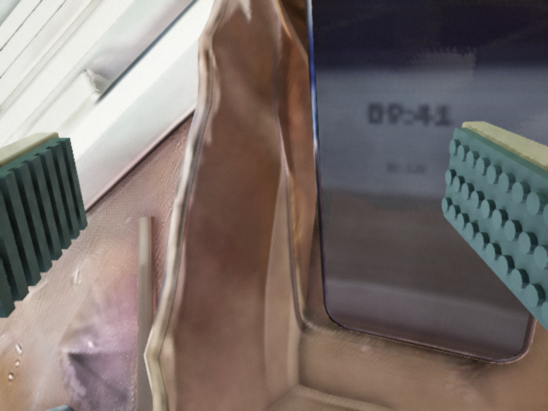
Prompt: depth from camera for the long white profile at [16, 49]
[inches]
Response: 11.9 in

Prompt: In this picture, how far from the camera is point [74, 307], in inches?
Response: 12.0 in

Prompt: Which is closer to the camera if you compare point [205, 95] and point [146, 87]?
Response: point [205, 95]

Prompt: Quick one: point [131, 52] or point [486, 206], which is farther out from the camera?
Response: point [131, 52]

